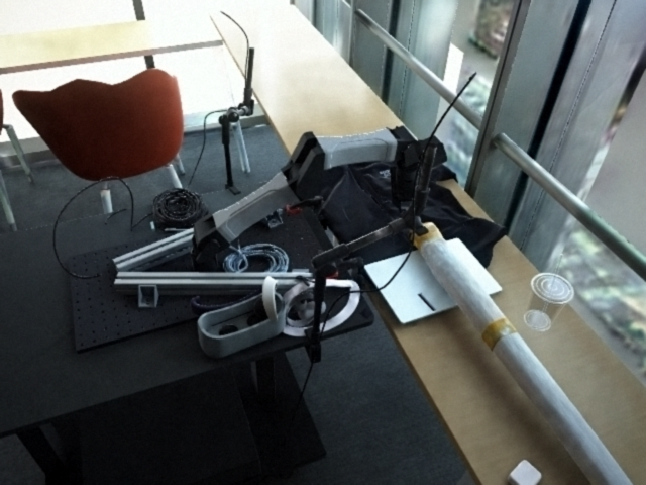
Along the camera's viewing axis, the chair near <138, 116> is two hundred nineteen centimetres out.
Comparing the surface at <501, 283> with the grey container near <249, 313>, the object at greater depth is the surface at <501, 283>.
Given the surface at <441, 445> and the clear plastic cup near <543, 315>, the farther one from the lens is the surface at <441, 445>.
